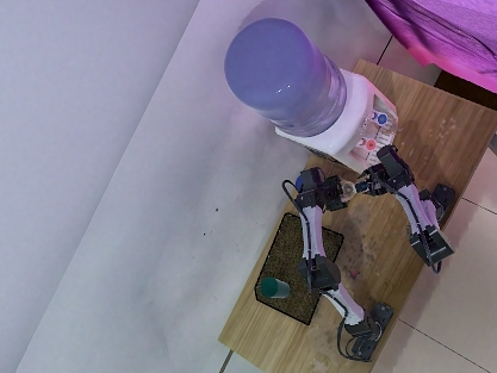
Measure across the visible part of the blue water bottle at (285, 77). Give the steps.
Actual span ≈ 26.2 cm
Edge pixels: (253, 110), (316, 47)
Span in the image = √((316 − 253)² + (110 − 47)²) = 89 px
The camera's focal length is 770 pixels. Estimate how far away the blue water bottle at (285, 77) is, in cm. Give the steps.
Distance from the camera = focal length × actual span / span in the image = 770 × 26.2 / 89 = 226.7 cm
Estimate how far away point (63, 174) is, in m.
2.013
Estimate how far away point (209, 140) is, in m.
2.419
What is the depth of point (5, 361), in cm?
213.6
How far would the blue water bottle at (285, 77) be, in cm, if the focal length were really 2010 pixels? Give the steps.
Distance from the camera = focal length × actual span / span in the image = 2010 × 26.2 / 89 = 591.7 cm
